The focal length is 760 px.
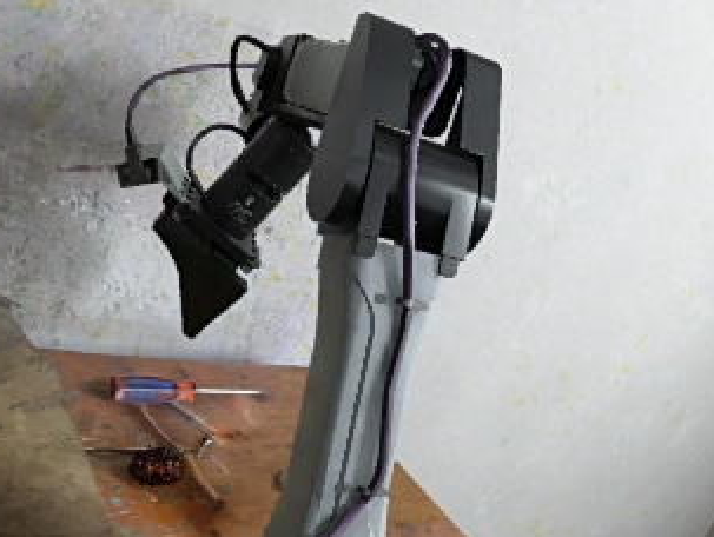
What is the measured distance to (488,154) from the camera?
1.399 feet

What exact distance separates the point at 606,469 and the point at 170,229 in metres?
1.27

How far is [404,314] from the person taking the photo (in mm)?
403

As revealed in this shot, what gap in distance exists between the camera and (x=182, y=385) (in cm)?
81.2

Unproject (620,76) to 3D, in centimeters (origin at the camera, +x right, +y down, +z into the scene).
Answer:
(41.2, -29.8, 111.7)

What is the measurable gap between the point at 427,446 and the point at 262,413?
469mm

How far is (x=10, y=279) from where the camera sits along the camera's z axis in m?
0.82

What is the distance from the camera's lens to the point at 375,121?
402 mm

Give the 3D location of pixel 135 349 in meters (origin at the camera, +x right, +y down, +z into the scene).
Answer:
(-0.278, 0.104, 0.931)

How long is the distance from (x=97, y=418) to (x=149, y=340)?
20.9cm

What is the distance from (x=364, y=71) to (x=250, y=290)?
0.61 meters

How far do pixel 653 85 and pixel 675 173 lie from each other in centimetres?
19.5

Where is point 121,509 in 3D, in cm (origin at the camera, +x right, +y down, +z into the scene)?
(-20.6, 21.1, 62.4)

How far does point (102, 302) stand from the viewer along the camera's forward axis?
885 mm

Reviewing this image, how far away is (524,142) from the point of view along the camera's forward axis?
1083 mm

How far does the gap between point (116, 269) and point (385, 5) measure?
0.45 m

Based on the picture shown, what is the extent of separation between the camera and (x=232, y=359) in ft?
3.29

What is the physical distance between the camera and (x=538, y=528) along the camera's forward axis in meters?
1.55
